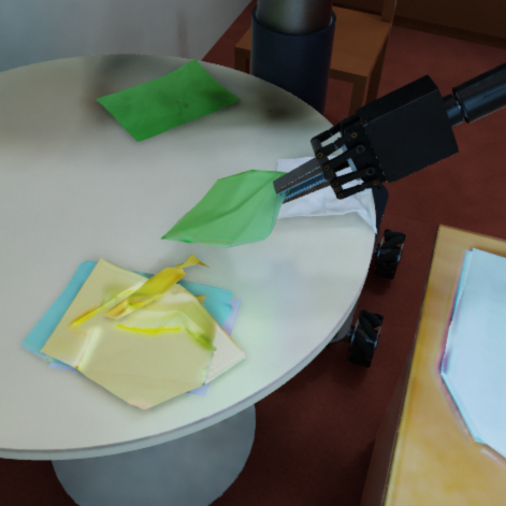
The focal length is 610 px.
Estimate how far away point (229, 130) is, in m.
1.04
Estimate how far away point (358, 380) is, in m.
1.57
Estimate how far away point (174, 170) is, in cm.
96.0
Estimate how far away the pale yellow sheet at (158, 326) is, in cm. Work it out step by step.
Actual span ≈ 16.1 cm
Endpoints: (118, 396), (182, 286)
Span in pixels = √((182 - 118)² + (396 - 286)²) = 127 px
Depth = focal length × actual span / span in pixels = 610 × 16.1 / 127 = 77.3 cm
